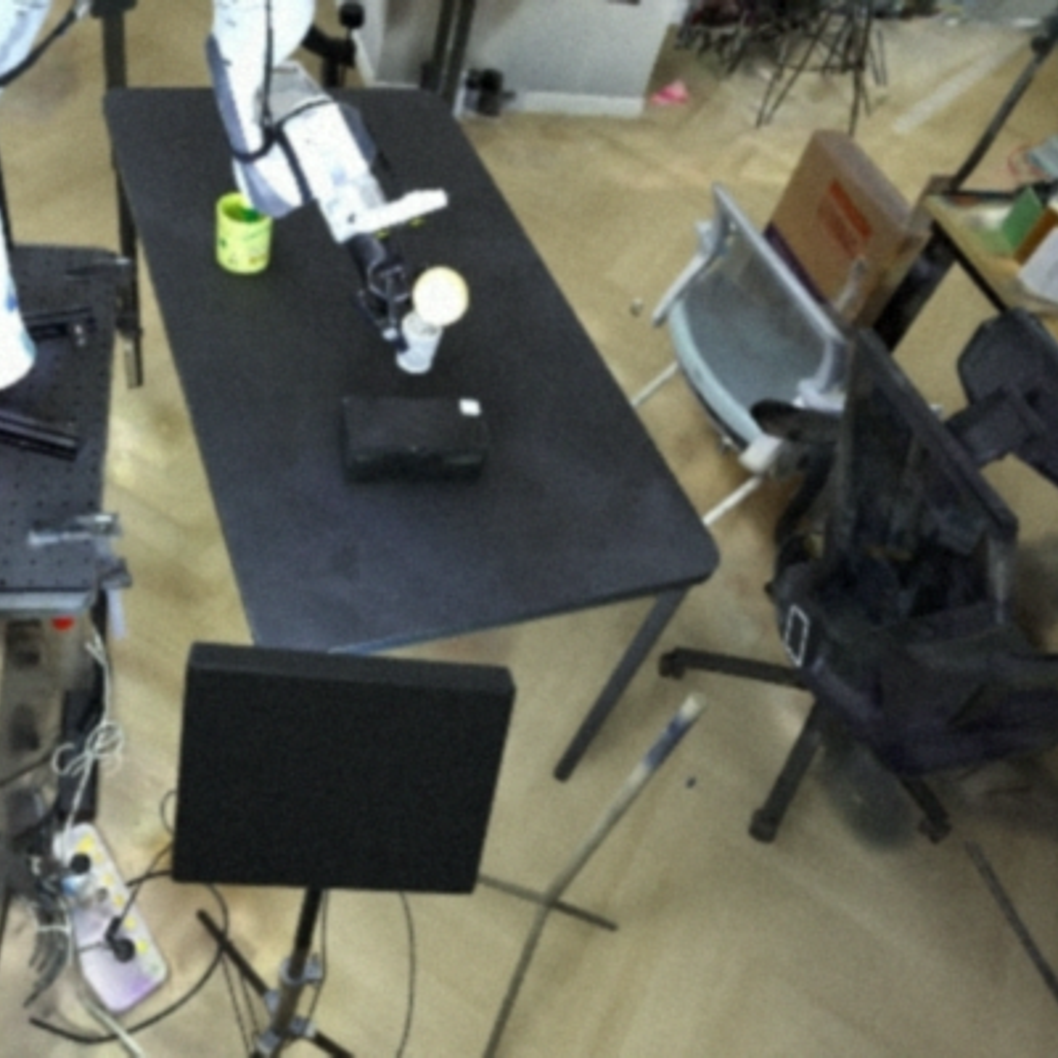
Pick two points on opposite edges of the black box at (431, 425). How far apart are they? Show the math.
Real size ≈ 19.4 cm
Opposite edges: (349, 425), (484, 425)
Size in the image = 484 - 349 = 135 px
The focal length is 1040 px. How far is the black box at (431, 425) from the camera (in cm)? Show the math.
Distance = focal length · real size / size in the image = 1040 · 19.4 / 135 = 149.5 cm
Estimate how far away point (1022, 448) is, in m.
1.400
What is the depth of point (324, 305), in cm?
169.3
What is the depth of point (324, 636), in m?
1.298
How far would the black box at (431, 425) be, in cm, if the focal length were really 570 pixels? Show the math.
Distance = focal length · real size / size in the image = 570 · 19.4 / 135 = 81.9 cm
